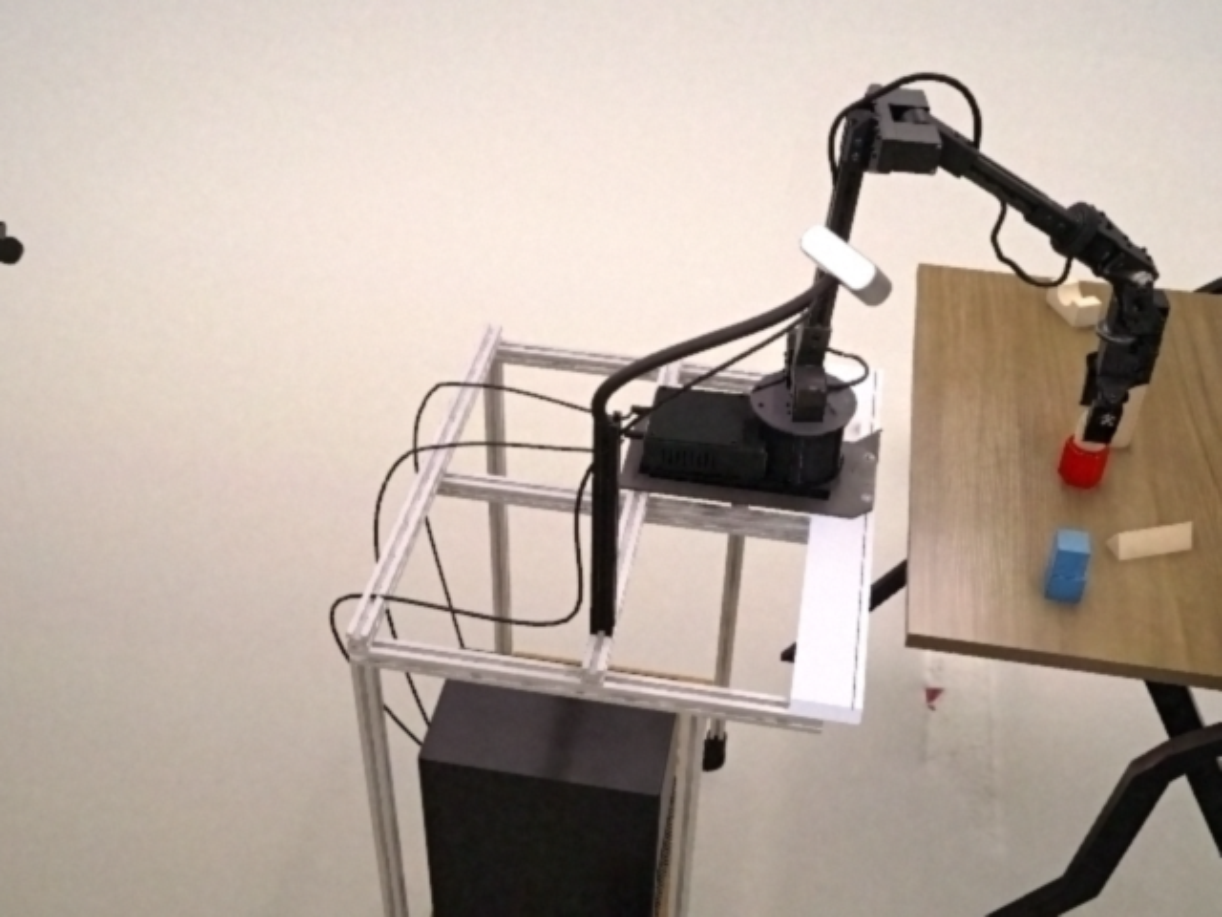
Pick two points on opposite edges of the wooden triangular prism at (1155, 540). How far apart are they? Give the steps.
True size ≈ 7.9 cm
Edges: (1111, 548), (1191, 535)
Apparent size = √((1191 − 1111)² + (548 − 535)²) = 81 px
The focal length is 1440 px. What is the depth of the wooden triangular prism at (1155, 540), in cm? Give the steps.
Depth = focal length × true size / apparent size = 1440 × 7.9 / 81 = 140.4 cm
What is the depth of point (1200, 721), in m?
1.26
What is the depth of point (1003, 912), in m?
1.46
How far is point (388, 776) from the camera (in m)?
1.40
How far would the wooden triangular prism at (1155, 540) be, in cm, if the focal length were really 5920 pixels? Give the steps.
Depth = focal length × true size / apparent size = 5920 × 7.9 / 81 = 577.4 cm
